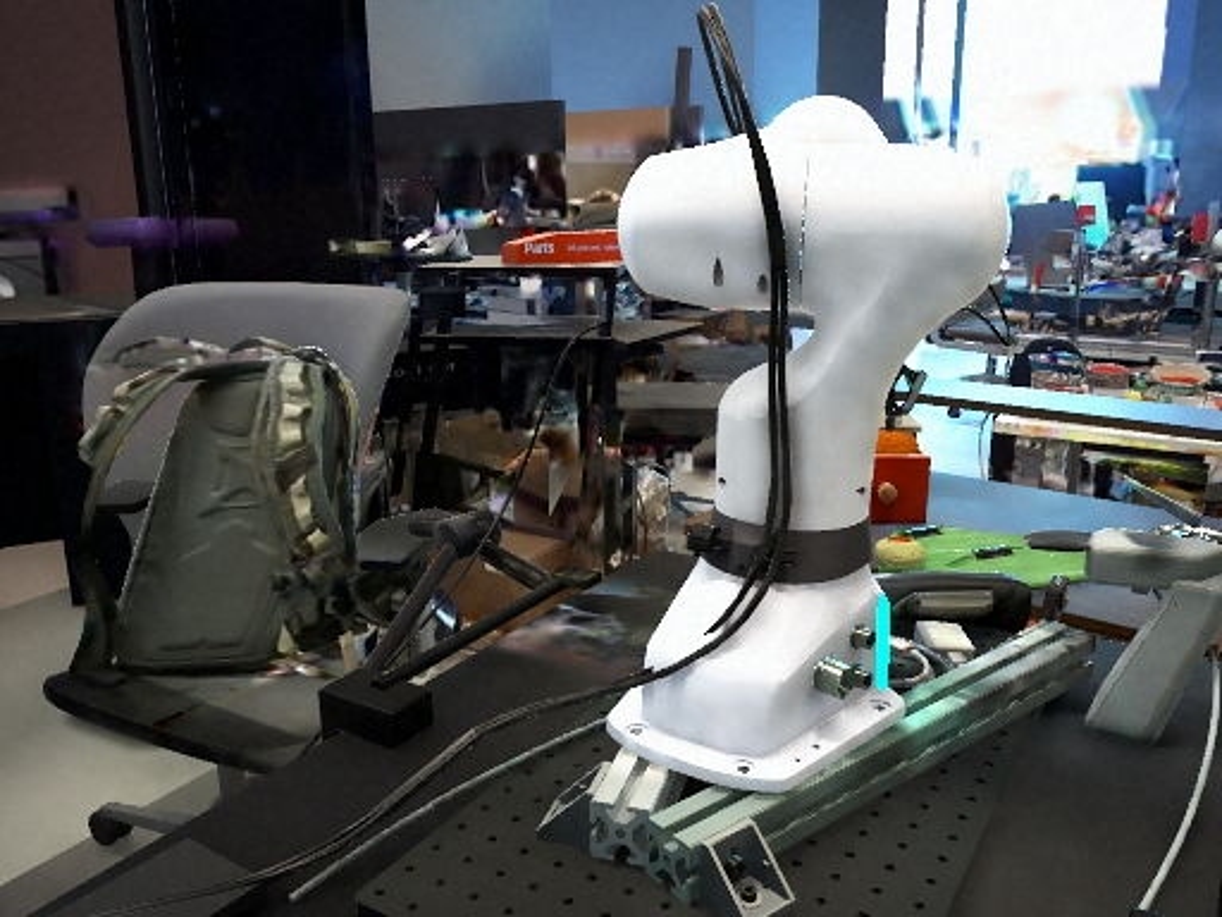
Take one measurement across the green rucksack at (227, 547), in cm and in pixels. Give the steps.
Actual size ≈ 45.3 cm
Opposite edges: (218, 363), (233, 666)
Size in pixels = √((233 − 218)² + (666 − 363)²) = 303 px
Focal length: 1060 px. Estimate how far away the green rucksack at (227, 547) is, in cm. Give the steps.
Depth = focal length × actual size / size in pixels = 1060 × 45.3 / 303 = 158.5 cm
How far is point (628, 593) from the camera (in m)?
1.112
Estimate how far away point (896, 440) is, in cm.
138.8
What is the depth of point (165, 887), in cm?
63.0
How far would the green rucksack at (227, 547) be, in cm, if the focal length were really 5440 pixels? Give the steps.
Depth = focal length × actual size / size in pixels = 5440 × 45.3 / 303 = 813.3 cm
